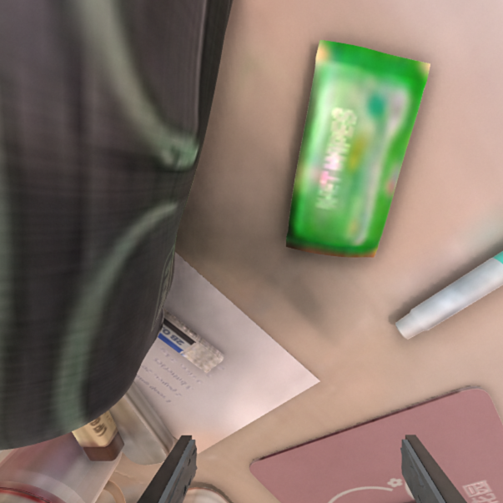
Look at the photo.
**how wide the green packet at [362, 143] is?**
I'd estimate 50 millimetres.

